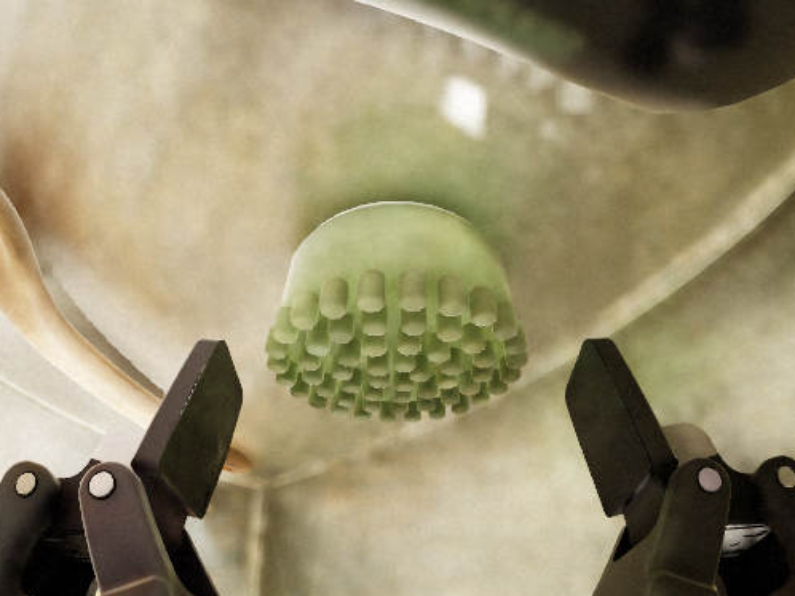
<question>How much jaw opening does the green scrub brush require? Answer in millimeters. Digits only.</question>
<answer>48</answer>
<question>Report the depth value at the green scrub brush. Answer in millimeters. Digits only.</question>
<answer>75</answer>
